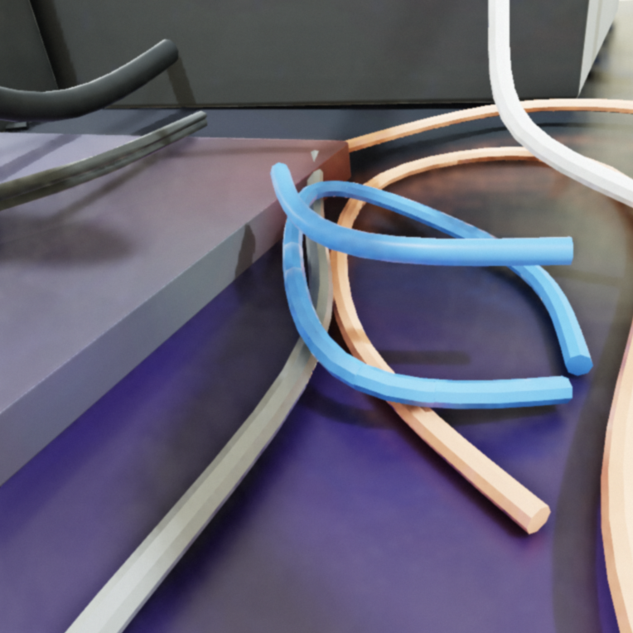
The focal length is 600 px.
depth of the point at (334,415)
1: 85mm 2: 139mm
2
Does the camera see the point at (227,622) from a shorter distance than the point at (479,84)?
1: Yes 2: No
1
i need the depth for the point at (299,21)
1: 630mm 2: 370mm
2
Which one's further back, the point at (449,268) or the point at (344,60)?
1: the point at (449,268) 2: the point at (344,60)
2
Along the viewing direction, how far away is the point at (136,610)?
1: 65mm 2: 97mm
2
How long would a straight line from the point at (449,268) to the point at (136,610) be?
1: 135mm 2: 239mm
1
